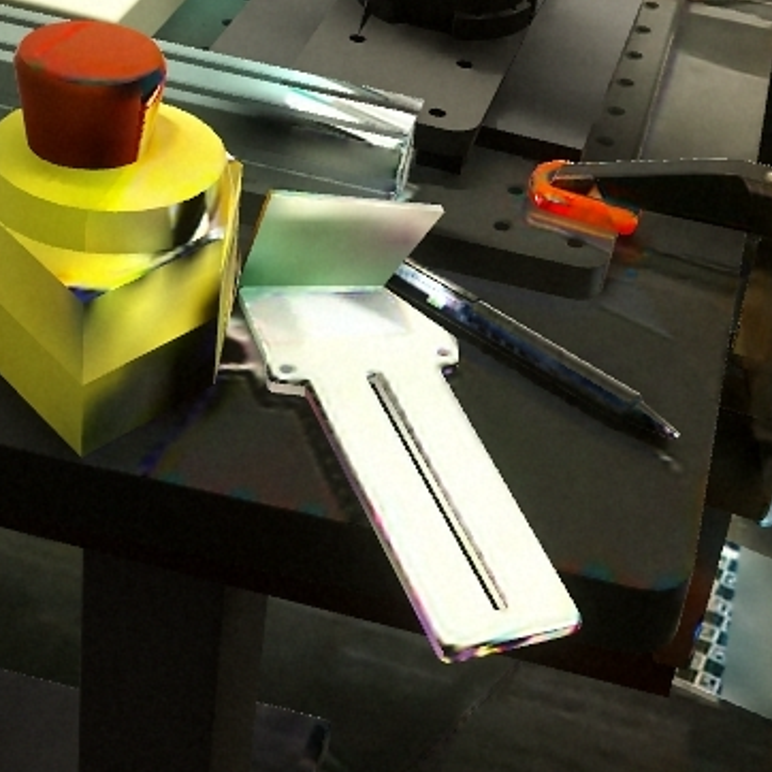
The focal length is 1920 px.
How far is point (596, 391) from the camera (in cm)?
58.6
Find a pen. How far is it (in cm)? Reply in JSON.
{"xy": [459, 299], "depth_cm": 61.1}
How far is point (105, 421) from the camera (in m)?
0.54
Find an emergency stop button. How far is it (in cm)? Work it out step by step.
Pixel: (133, 271)
Opposite edges: (93, 21), (93, 452)
Span in pixels = 452 - 21 = 431 px
Actual span ≈ 11.9 cm
Distance from the camera = focal length * actual span / span in pixels = 1920 * 11.9 / 431 = 53.0 cm
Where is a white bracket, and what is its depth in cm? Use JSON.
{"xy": [325, 267], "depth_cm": 61.1}
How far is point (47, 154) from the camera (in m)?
0.53
